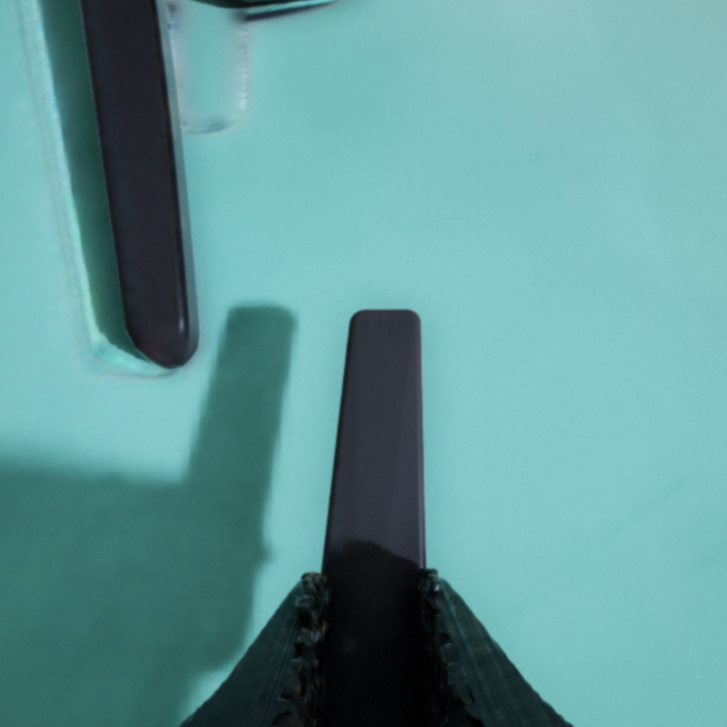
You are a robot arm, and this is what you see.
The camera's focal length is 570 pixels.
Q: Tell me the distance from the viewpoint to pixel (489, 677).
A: 64 mm.
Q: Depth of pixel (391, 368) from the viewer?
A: 110 mm.
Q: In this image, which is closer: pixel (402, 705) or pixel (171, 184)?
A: Pixel (402, 705).
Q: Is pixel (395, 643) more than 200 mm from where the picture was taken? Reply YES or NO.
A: NO.
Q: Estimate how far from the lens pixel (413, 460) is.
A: 104 mm.
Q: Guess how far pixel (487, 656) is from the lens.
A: 68 mm.
